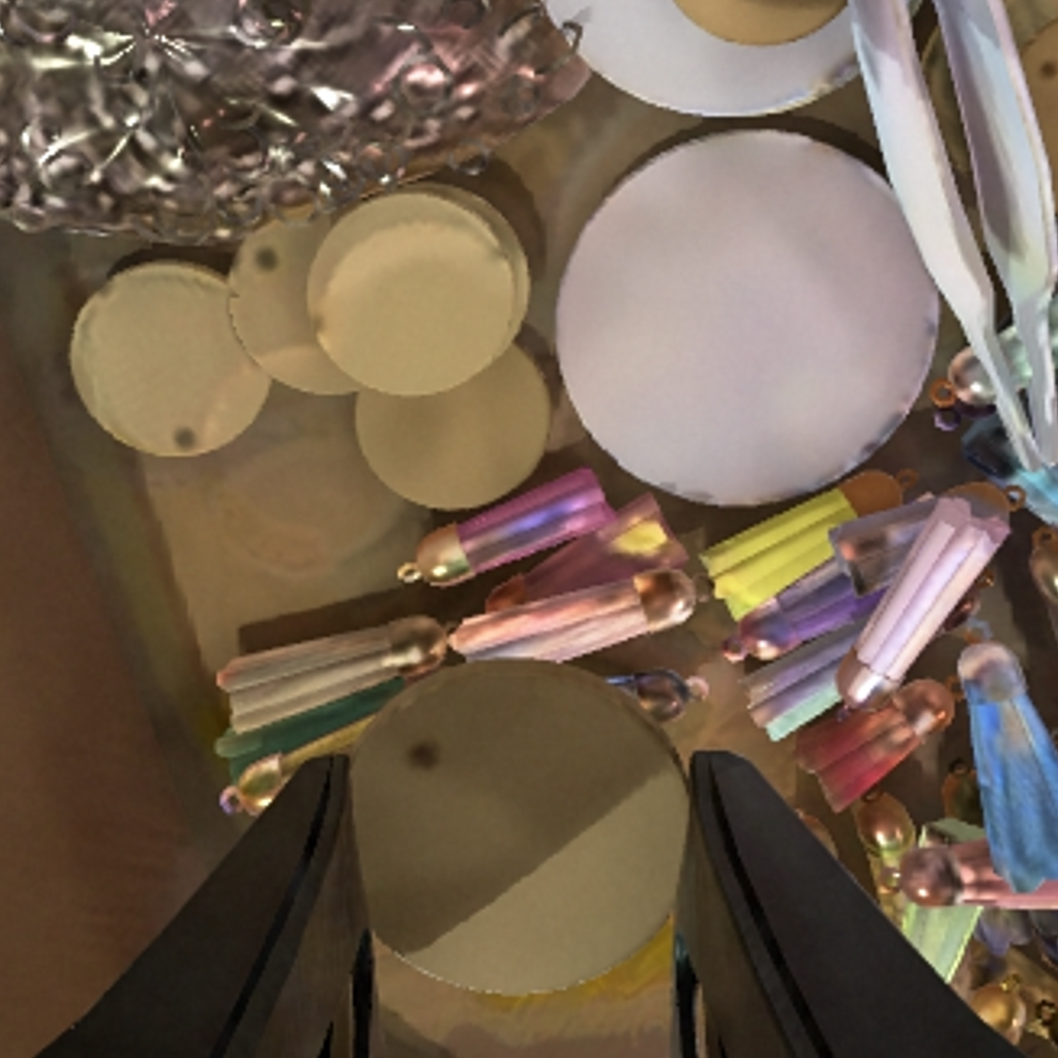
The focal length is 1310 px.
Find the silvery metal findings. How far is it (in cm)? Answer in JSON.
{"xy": [418, 53], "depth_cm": 15.6}
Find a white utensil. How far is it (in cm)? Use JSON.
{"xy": [1017, 186], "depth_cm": 15.4}
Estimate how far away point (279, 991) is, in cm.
6.5
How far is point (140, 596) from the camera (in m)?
0.186
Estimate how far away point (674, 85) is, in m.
0.165
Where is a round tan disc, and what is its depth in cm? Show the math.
Pixel: (435, 457)
Endpoints: (369, 463), (552, 405)
Size in pixels = √((552 − 369)² + (463 − 405)²) = 192 px
Physical size ≈ 2.6 cm
Depth = focal length × physical size ÷ size in pixels = 1310 × 2.6 ÷ 192 = 17.7 cm
